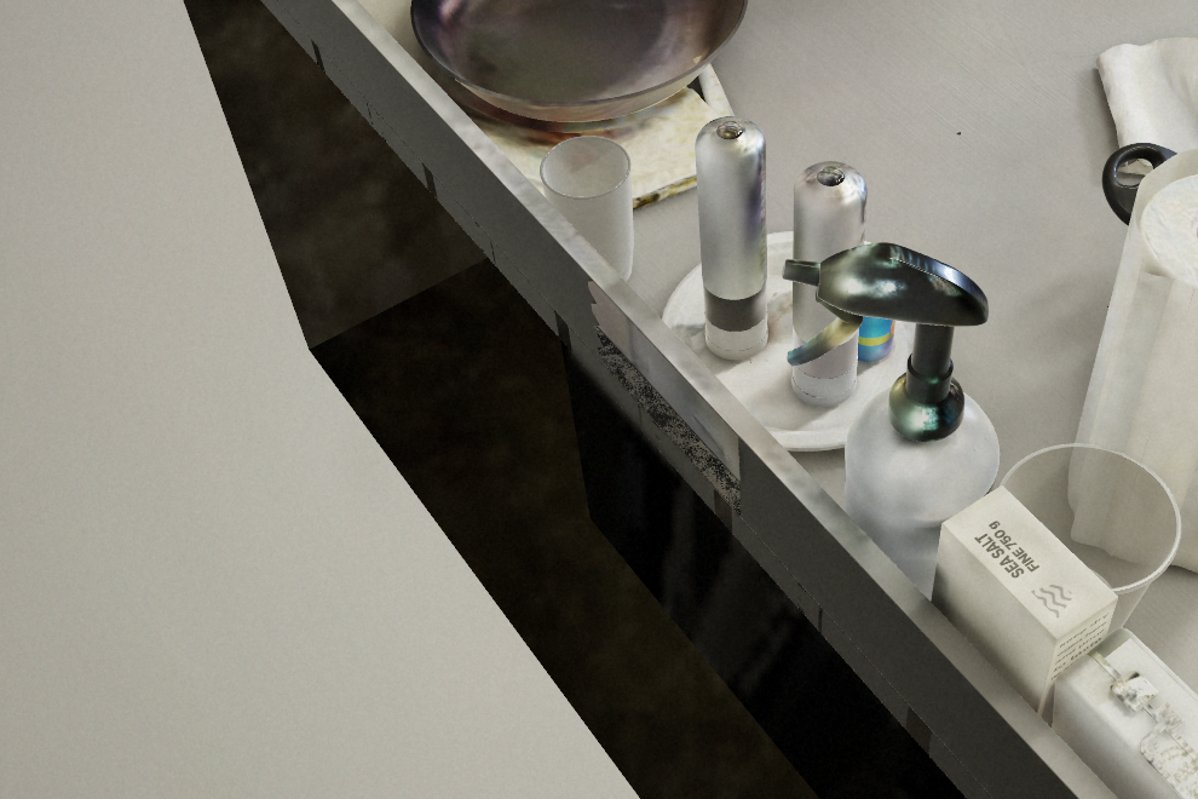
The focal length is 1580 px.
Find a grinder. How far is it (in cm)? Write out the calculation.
Pixel: (727, 333)
Edge pixels: (705, 322), (767, 319)
Apparent size = √((767 − 705)² + (322 − 319)²) = 62 px
Actual size ≈ 4.8 cm
Distance = focal length × actual size ÷ apparent size = 1580 × 4.8 ÷ 62 = 122.3 cm
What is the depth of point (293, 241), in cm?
235.9
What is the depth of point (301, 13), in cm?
152.6
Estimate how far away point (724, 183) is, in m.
1.10
